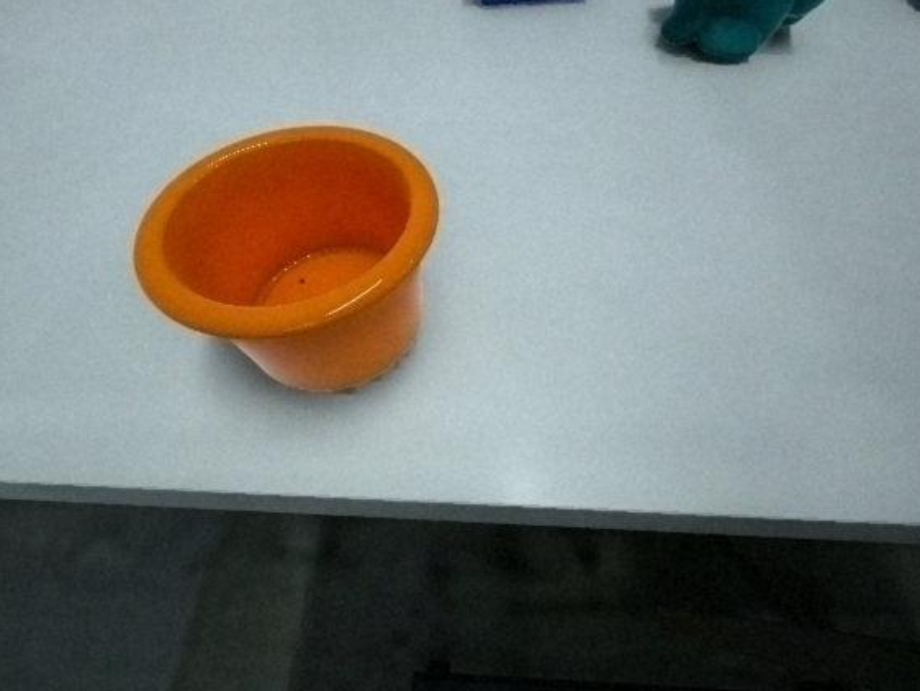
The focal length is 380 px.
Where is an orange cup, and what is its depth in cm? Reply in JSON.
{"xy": [256, 221], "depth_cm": 8.5}
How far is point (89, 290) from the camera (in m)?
0.102
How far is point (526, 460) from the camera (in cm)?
7.5
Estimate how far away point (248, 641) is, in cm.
55.1
